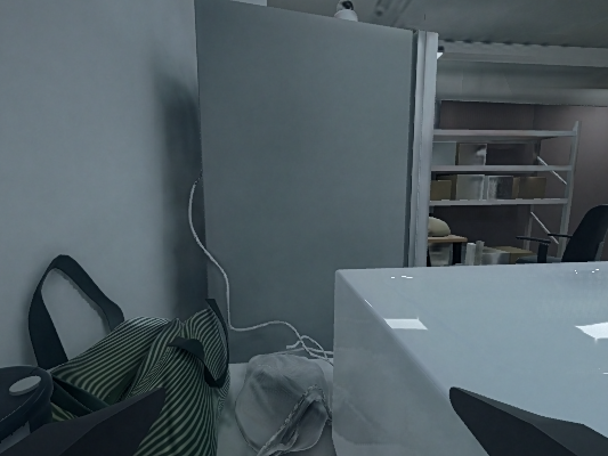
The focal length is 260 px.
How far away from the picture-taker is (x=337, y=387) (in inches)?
13.83

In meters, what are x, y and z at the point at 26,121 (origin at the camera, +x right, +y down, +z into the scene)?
(-0.305, -0.117, 0.278)

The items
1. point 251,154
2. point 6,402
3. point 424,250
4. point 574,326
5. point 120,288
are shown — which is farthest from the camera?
point 424,250

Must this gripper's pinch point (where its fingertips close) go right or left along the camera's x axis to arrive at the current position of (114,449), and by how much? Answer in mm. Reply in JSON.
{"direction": "left", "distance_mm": 49}

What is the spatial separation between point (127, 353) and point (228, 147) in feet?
1.313

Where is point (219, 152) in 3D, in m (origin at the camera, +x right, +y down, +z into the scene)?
(-0.177, -0.157, 0.541)

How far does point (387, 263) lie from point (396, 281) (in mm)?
385

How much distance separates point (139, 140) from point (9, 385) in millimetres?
489

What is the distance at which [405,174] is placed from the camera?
26.35 inches

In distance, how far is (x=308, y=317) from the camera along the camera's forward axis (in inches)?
25.15

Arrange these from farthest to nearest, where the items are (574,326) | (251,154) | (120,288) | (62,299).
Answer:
(251,154) → (120,288) → (62,299) → (574,326)

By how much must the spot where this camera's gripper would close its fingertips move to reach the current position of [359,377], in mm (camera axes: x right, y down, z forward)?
(54, 89, 157)

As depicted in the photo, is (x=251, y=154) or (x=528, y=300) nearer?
(x=528, y=300)

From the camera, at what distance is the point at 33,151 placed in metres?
0.285

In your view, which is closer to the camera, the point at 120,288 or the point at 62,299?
the point at 62,299

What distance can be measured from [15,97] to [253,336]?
21.66 inches

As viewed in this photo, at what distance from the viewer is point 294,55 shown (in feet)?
1.845

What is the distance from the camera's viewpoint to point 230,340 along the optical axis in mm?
592

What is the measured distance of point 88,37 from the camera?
37.9 cm

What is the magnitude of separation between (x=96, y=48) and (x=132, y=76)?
108mm

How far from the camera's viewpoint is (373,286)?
0.955 ft

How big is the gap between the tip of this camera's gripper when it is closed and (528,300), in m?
0.267

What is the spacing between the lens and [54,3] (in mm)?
318

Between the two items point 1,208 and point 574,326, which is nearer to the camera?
point 574,326

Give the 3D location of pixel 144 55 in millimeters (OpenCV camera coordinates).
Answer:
(-343, -370, 552)

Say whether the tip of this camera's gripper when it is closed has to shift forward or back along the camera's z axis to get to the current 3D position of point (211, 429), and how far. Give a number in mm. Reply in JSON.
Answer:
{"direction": "forward", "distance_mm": 189}

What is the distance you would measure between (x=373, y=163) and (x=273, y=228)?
288mm
